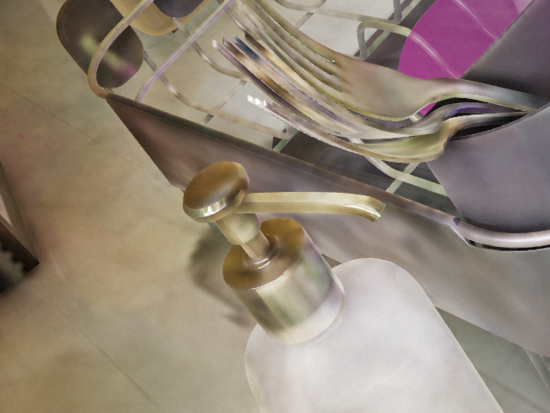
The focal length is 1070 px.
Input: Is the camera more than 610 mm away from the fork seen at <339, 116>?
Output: No
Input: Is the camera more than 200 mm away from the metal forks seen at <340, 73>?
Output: Yes
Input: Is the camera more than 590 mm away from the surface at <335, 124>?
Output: No
